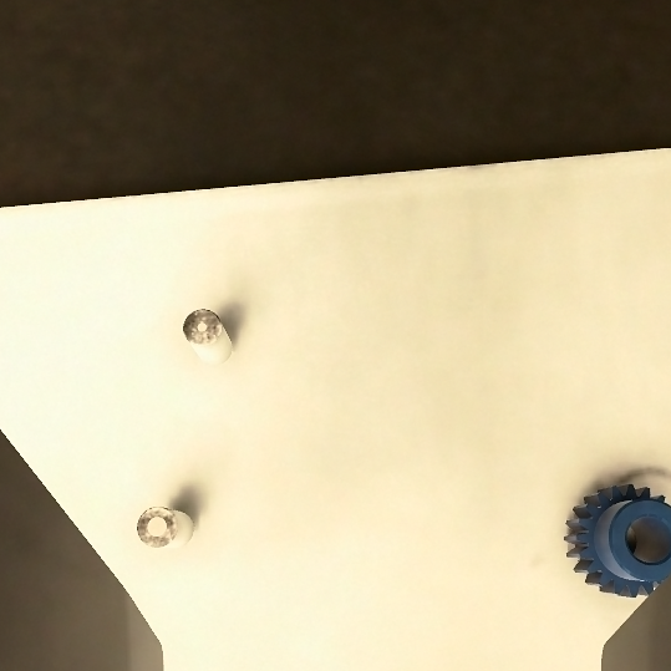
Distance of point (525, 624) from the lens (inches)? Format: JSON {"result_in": 7.0}
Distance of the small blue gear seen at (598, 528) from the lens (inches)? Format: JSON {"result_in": 6.7}
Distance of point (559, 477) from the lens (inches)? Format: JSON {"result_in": 7.3}
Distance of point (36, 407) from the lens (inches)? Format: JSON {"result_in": 7.5}
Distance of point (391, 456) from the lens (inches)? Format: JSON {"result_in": 7.3}
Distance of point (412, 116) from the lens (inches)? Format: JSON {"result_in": 8.4}
